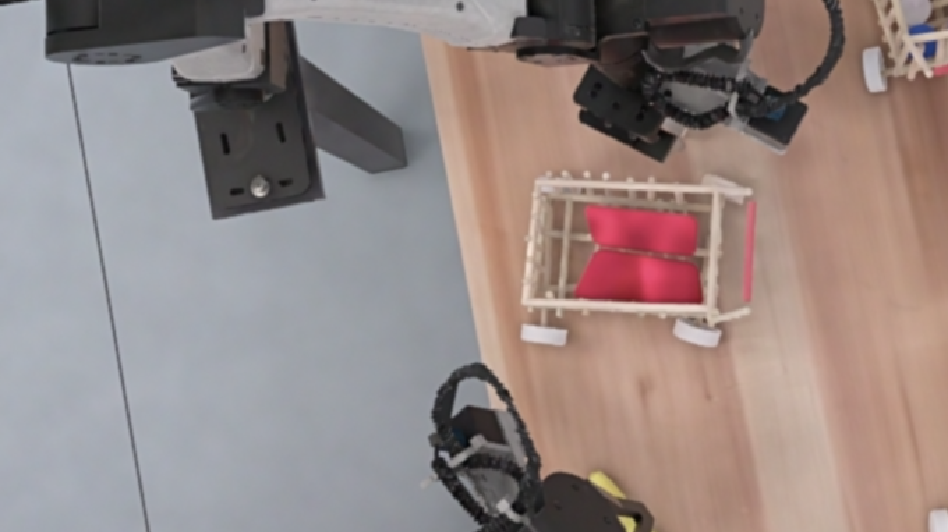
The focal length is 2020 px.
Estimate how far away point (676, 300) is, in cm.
133.1
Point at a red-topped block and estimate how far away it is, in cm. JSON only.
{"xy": [676, 230], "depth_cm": 133.6}
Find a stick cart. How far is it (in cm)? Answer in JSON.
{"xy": [548, 336], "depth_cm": 137.6}
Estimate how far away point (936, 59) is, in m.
1.346
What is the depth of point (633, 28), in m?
1.167
